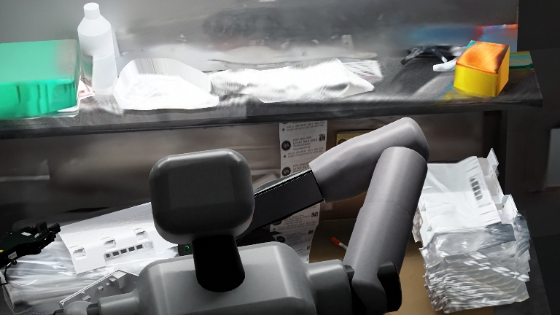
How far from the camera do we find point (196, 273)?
239.8 cm

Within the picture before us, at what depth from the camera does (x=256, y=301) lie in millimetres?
2358

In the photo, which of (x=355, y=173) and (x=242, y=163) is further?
(x=355, y=173)

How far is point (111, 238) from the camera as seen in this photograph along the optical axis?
3093 millimetres

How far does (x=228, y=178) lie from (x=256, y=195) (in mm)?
313

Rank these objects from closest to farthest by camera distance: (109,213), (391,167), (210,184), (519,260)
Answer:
(210,184)
(391,167)
(519,260)
(109,213)

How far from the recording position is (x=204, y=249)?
7.761 ft

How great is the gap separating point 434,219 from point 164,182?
0.880 metres

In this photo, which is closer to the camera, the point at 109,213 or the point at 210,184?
the point at 210,184

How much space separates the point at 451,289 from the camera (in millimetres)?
3049

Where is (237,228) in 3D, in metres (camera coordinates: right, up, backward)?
(-0.062, -0.103, -2.332)

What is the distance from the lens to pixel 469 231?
3017 millimetres

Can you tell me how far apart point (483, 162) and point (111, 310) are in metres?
1.059

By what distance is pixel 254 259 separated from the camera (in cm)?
243.7

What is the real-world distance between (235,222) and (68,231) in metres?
0.922

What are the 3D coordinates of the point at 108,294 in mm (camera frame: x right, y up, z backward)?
(-311, -247, -2904)

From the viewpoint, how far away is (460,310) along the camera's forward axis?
10.105 feet
